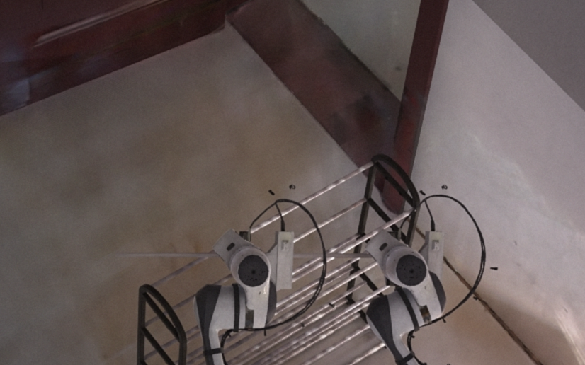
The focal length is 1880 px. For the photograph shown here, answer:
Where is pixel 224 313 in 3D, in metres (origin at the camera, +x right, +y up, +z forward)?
(-0.151, -0.289, 4.168)

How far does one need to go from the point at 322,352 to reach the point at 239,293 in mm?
896

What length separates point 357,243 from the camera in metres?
4.67

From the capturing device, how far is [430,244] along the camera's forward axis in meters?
4.36

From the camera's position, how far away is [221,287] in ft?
13.77

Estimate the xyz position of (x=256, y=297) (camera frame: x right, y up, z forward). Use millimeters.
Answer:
(-81, -254, 4158)

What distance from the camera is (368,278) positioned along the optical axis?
16.988 ft

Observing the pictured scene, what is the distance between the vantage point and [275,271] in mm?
4316

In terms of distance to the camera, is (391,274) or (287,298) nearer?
(391,274)

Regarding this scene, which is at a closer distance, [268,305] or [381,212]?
[268,305]

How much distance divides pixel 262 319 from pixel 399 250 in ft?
1.14

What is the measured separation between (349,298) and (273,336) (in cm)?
35.9

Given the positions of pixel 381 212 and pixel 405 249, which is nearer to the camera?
pixel 405 249

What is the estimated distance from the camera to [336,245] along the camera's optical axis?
504.3 cm

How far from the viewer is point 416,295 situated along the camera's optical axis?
4204 mm

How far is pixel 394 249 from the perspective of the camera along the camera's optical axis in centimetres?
429.3

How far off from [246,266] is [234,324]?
141mm
